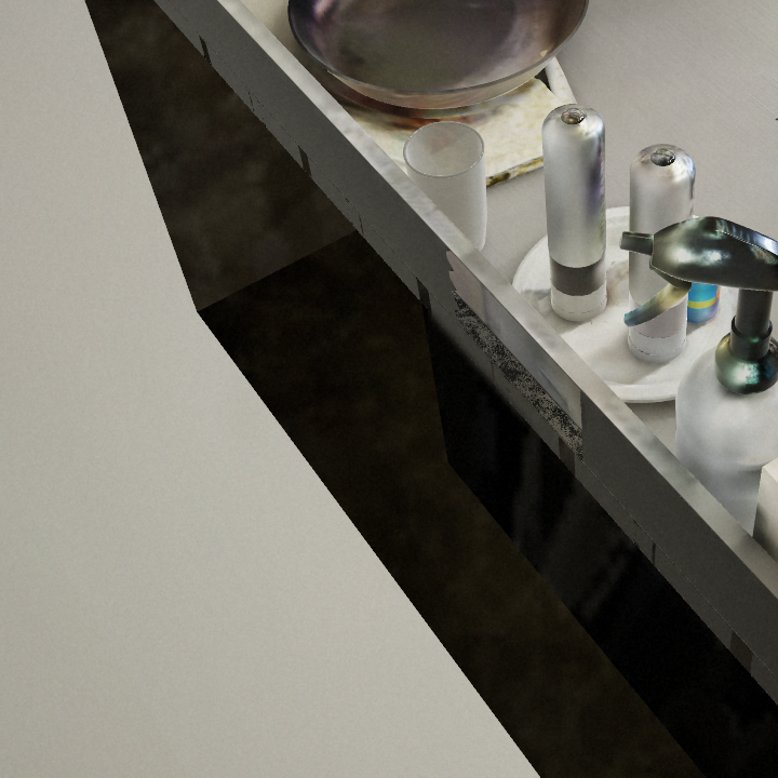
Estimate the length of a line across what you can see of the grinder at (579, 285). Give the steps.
Real size ≈ 4.8 cm
Opposite edges: (551, 287), (606, 285)
Apparent size = √((606 - 551)² + (287 - 285)²) = 55 px
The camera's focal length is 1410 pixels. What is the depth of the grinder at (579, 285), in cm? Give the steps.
Distance = focal length × real size / apparent size = 1410 × 4.8 / 55 = 123.1 cm
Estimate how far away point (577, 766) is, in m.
1.959
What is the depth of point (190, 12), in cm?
152.6
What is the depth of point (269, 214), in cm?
247.3
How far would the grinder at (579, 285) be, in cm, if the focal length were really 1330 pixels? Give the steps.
Distance = focal length × real size / apparent size = 1330 × 4.8 / 55 = 116.1 cm
